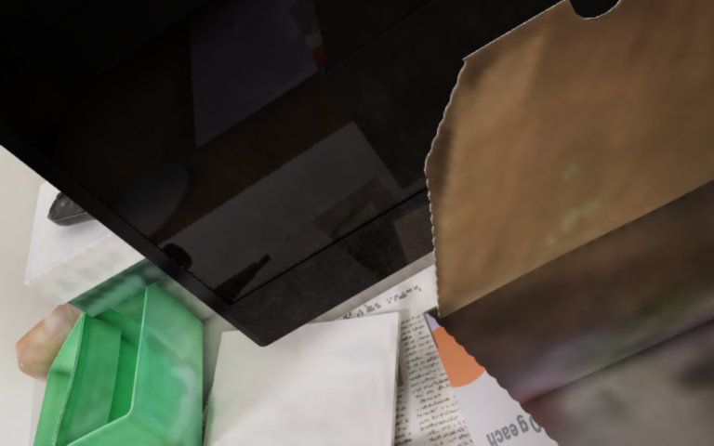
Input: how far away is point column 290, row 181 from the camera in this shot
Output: 15.8in
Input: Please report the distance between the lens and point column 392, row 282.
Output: 20.5in
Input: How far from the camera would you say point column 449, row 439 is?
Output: 16.5in
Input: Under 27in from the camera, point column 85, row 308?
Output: Yes
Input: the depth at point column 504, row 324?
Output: 13.6in
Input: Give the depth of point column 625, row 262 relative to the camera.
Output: 13.0in
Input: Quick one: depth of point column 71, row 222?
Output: 19.6in
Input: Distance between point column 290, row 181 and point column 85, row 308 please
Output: 9.8in
